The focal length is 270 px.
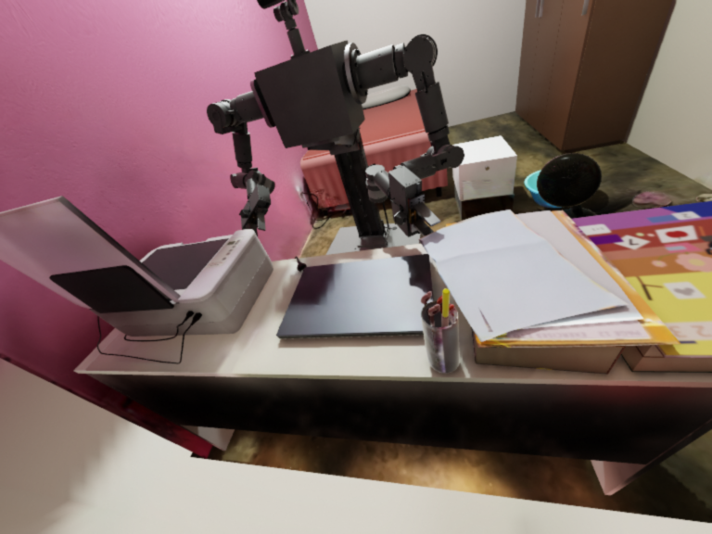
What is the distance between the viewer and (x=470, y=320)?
1.329 ft

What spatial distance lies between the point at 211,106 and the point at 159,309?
80.5 cm

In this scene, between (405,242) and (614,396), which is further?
(405,242)

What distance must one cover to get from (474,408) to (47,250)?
93.5 centimetres

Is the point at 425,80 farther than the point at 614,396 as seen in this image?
Yes

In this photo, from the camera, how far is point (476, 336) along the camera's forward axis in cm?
38.4

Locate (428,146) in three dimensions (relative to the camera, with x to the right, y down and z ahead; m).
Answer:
(0.559, -0.928, 2.062)

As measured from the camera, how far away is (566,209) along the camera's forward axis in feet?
5.77

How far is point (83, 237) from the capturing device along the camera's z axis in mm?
501

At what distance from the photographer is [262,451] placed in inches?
46.08

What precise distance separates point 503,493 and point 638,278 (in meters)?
0.85

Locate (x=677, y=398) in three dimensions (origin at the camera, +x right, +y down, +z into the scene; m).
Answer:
(0.515, 0.210, 0.431)

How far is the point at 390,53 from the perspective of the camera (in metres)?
0.80

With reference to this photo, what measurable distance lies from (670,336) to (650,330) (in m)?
0.02

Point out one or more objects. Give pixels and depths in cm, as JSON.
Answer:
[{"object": "white paper sheets", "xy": [508, 281], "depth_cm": 43.8}, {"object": "orange folder", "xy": [650, 318], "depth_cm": 34.8}, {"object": "black oval disc", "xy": [580, 178], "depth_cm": 140.8}, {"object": "grey laptop", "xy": [367, 291], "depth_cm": 66.0}, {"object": "paper sheet", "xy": [548, 231], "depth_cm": 51.4}, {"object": "white printer", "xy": [109, 286], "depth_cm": 60.3}]

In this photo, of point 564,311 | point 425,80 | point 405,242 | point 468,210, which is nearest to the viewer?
point 564,311

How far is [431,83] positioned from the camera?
31.08 inches

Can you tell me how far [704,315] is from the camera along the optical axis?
357 mm
